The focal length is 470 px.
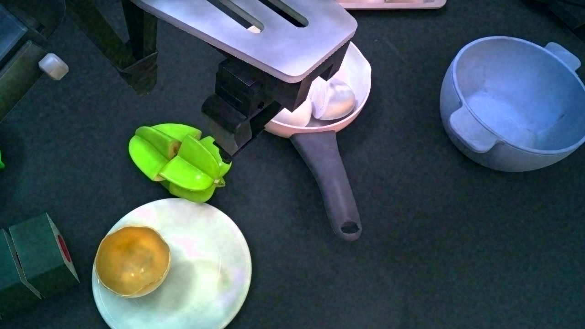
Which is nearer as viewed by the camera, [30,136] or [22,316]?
[22,316]

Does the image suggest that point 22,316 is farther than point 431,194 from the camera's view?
No

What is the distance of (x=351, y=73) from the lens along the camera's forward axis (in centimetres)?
41.1

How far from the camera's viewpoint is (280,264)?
1.075 feet

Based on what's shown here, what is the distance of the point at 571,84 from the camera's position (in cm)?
40.0

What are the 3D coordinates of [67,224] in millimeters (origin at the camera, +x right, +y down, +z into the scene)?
(-152, 40, 318)

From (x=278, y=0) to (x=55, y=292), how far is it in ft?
0.76

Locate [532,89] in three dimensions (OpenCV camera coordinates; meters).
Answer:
(0.219, -0.068, 0.429)

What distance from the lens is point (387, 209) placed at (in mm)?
364

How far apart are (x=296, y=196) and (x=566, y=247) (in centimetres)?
21.9

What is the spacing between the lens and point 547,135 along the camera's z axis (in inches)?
16.31

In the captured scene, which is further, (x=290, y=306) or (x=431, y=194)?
(x=431, y=194)

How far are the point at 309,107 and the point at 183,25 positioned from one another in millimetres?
221

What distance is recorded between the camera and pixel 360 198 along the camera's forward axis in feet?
1.20

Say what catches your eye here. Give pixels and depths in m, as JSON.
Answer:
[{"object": "green toy food", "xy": [198, 174], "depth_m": 0.309}, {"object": "bowl", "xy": [500, 123], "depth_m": 0.424}]

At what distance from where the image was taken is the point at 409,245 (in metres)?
0.35

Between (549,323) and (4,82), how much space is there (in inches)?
14.36

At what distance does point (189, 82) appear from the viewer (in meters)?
0.40
